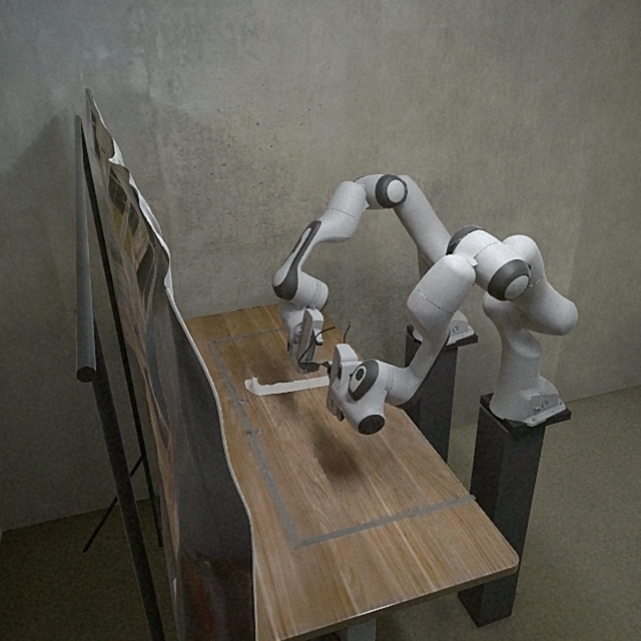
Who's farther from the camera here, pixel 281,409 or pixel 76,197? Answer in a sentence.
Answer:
Pixel 281,409 is further away.
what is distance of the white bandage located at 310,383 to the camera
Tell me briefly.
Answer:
Roughly 203 centimeters from the viewpoint.
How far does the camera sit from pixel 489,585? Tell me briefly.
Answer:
About 209 centimeters from the camera.
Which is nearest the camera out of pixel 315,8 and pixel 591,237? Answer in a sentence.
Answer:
Pretty sure it's pixel 315,8.
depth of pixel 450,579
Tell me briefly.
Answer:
Roughly 133 centimeters from the viewpoint.
